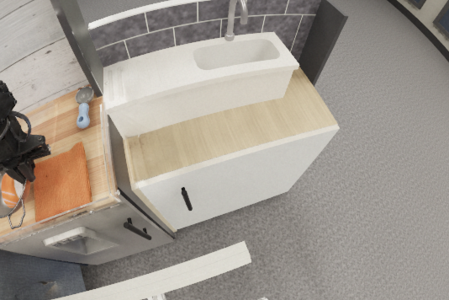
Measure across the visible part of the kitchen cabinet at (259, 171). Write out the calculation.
Real span ~ 45.7 cm
Edge pixels: (154, 206), (321, 151)
Span in the image = sqrt((321 - 154)**2 + (206 - 151)**2) = 176 px
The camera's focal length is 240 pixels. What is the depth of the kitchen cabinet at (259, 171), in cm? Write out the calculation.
Distance = focal length * real span / span in the image = 240 * 45.7 / 176 = 62.3 cm
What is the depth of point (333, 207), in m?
0.97
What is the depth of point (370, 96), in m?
1.26
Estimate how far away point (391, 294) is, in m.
0.85
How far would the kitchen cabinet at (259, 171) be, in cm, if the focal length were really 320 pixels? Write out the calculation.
Distance = focal length * real span / span in the image = 320 * 45.7 / 176 = 83.1 cm
